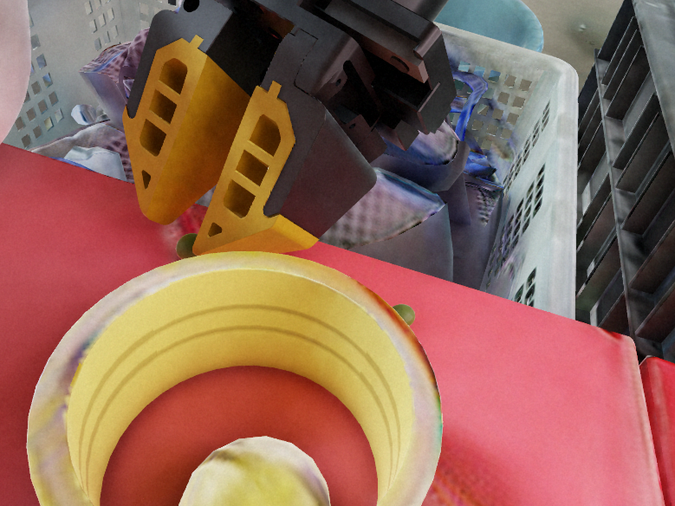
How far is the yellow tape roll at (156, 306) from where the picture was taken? 159 mm
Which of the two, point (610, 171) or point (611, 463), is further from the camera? point (610, 171)
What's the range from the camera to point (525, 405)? 200 mm
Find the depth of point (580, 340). 224 mm
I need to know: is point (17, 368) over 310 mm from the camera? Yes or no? no
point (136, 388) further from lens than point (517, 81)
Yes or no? no
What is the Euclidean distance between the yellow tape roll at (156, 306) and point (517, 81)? 477 mm
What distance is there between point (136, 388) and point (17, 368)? 42 mm
